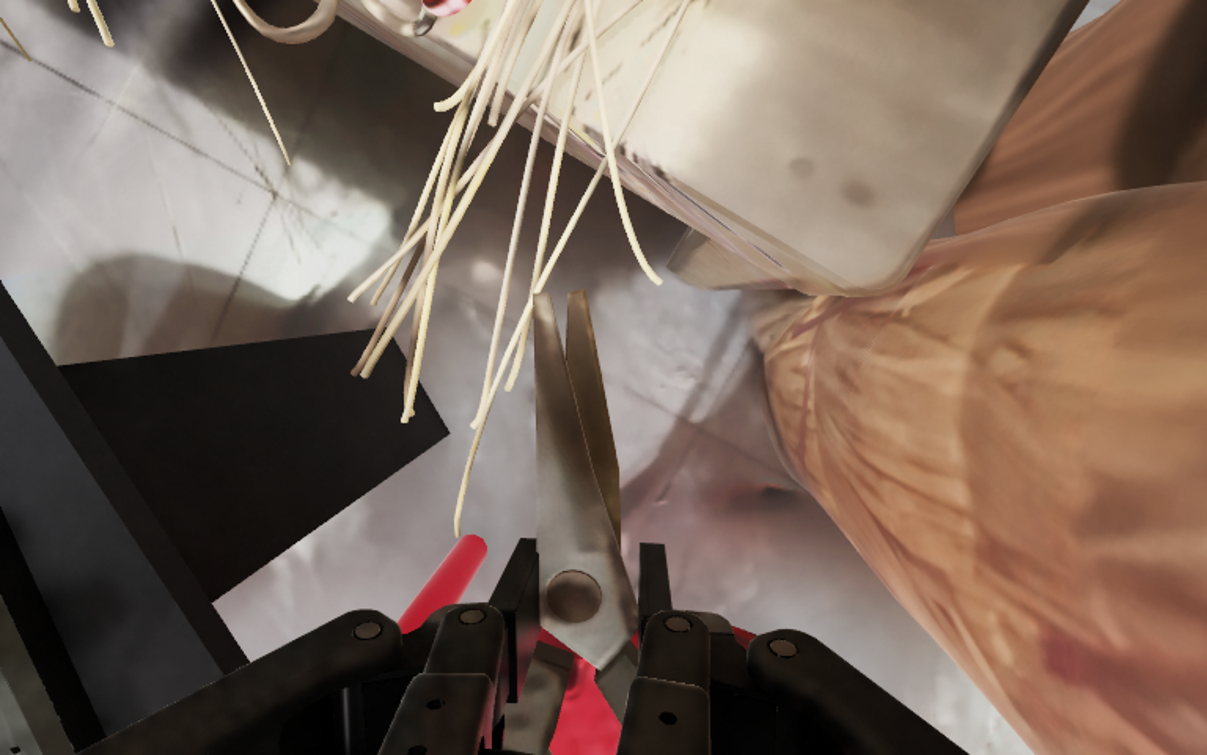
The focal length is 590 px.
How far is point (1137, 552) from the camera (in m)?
0.158
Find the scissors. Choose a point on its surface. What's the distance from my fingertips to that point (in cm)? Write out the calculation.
Where the fingertips would meet: at (592, 575), depth ≈ 15.7 cm
Scissors: at (590, 609), depth ≈ 14.6 cm
Forward = object depth - fingertip depth = 14.6 - 15.7 = -1.1 cm
Right of the fingertips ≈ 0.0 cm
Down from the fingertips ≈ 0.5 cm
Total distance = sqrt(forward^2 + right^2 + down^2) = sqrt((-1.1)^2 + 0.0^2 + 0.5^2) = 1.2 cm
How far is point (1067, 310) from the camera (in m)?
0.215
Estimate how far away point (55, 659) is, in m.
0.214
